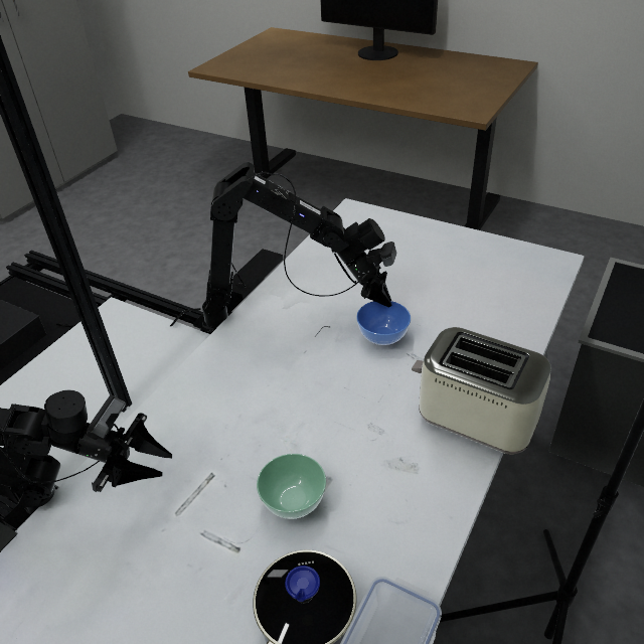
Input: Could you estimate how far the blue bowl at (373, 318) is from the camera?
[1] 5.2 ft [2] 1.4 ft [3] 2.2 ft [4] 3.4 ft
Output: 1
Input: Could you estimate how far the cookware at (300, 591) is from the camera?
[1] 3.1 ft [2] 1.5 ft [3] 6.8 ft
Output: 1
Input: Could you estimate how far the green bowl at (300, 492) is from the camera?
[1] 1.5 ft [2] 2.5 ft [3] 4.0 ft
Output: 3
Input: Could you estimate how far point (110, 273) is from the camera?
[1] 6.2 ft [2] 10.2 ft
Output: 2
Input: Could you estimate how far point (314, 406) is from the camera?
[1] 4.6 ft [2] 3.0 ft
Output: 1
